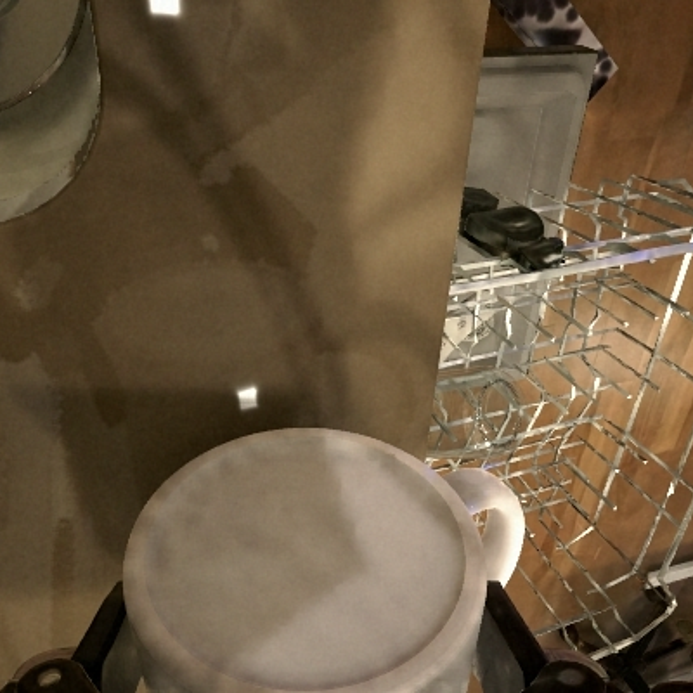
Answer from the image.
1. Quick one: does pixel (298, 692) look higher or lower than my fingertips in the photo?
Lower.
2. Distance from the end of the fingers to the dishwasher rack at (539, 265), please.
0.30 m.
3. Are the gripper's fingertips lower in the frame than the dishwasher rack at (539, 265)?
Yes.
